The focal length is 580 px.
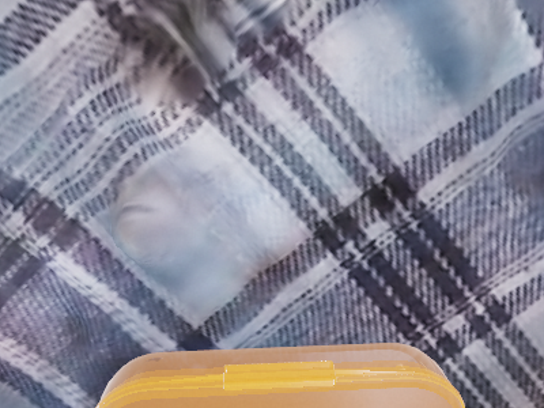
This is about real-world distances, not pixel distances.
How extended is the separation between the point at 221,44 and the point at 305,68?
0.012 m

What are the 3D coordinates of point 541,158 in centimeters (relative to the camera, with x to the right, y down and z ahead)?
(4.5, -0.8, 9.6)

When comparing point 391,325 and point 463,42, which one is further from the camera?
point 391,325

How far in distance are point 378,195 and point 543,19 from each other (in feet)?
0.115

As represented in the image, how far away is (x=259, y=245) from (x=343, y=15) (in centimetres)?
3.9

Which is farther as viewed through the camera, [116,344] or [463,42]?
[116,344]

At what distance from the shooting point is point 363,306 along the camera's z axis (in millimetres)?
102

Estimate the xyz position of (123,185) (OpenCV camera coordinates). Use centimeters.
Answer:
(-2.3, -0.3, 9.0)

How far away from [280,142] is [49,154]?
34 mm

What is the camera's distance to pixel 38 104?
0.274ft

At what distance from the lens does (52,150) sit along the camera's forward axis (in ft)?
0.280

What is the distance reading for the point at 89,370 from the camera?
0.104 m

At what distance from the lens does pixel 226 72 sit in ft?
0.266

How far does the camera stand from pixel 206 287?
98mm

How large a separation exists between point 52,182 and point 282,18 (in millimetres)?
43

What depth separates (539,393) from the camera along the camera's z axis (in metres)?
0.111

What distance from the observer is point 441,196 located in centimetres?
9.4

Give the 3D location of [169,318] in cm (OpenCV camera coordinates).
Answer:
(-1.8, 2.0, 9.9)

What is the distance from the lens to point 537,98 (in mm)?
90

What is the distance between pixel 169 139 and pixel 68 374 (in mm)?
50

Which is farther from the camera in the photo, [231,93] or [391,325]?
[391,325]
